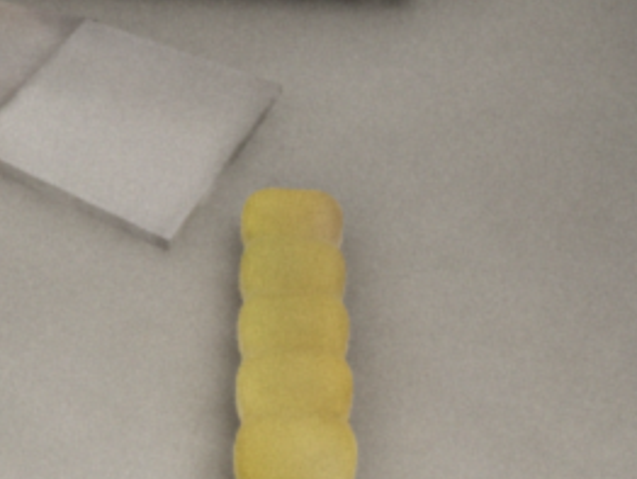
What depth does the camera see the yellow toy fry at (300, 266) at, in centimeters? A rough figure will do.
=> about 17 centimeters
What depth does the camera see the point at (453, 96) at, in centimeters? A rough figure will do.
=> about 23 centimeters
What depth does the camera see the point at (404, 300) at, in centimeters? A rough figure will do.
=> about 18 centimeters
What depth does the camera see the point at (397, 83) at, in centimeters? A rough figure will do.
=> about 23 centimeters
